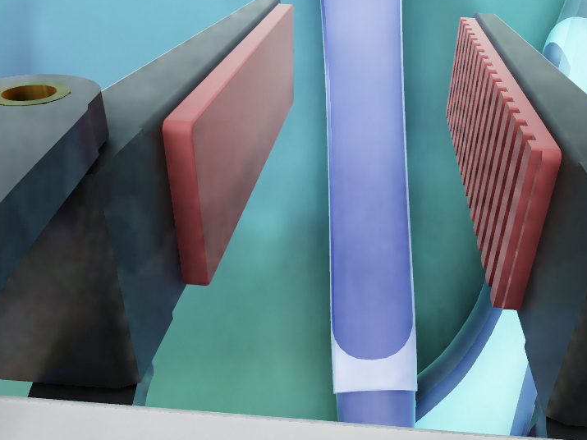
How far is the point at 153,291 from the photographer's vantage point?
5.9 centimetres

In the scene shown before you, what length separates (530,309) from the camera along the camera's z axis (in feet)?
0.193

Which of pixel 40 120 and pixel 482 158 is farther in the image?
pixel 482 158

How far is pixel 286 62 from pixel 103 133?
6.9cm

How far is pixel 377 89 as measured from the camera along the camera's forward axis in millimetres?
140

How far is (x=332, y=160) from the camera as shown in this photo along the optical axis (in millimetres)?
138

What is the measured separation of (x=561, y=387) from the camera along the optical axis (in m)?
0.049

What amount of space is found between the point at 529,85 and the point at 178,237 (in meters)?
0.048

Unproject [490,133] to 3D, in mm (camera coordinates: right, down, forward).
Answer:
(28, -12, 74)

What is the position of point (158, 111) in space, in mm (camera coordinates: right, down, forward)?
(-14, -11, 58)

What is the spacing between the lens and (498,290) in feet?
0.206

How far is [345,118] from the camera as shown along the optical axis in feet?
0.458

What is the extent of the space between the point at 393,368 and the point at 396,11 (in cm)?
9.4

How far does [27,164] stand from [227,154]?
1.46 inches

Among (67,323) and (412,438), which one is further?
(67,323)

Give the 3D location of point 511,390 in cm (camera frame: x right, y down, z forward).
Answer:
(5.2, 4.1, 12.4)

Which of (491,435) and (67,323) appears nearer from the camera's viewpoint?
(491,435)

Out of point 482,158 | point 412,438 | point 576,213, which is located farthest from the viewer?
point 482,158

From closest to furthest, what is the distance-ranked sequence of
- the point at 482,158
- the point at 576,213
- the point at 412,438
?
the point at 412,438
the point at 576,213
the point at 482,158

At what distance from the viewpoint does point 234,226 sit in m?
0.079

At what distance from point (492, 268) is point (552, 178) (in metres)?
0.016

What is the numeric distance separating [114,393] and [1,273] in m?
0.029

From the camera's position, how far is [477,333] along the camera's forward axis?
0.130 m
